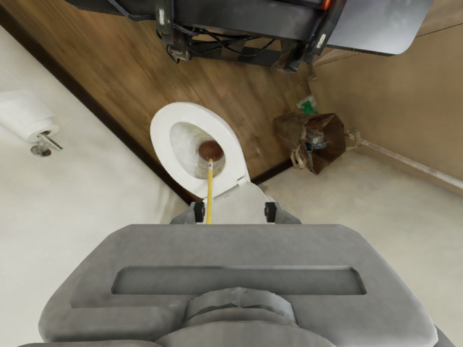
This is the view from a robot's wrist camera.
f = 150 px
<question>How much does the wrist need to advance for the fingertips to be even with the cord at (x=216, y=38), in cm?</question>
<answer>24.8 cm</answer>
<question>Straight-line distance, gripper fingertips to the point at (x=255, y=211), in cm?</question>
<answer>42.7 cm</answer>
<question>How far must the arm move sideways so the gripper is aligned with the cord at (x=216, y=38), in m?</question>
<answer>0.036 m to the left</answer>
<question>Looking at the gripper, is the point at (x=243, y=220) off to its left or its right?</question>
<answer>Right</answer>
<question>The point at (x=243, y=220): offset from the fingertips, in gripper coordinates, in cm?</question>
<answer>4.5 cm to the right; 29.6 cm down; 31.2 cm forward</answer>
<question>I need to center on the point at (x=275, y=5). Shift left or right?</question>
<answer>Right</answer>
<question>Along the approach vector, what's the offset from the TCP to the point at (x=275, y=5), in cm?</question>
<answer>18.0 cm</answer>
